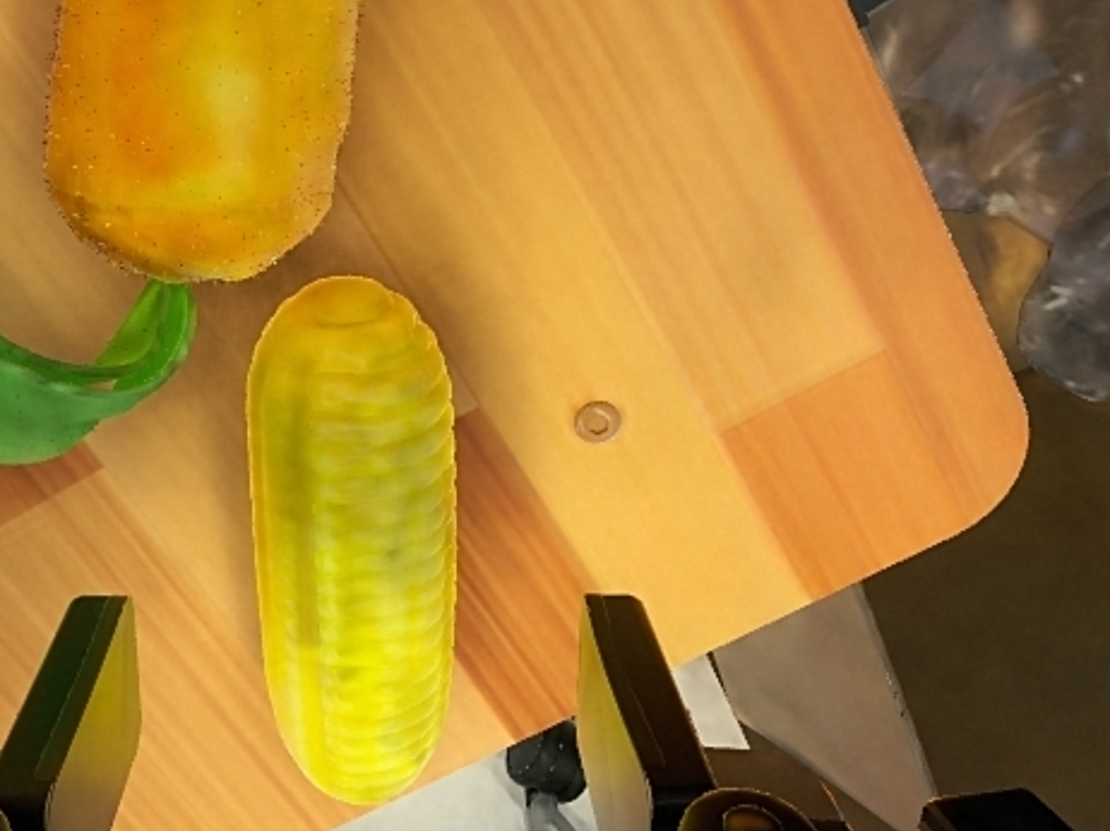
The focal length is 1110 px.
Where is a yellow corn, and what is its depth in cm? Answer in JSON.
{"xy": [376, 688], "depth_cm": 16.4}
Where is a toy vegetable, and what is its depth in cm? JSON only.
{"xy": [186, 49], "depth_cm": 12.5}
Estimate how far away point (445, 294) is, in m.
0.175
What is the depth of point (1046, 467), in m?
0.718
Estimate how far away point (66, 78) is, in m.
0.132
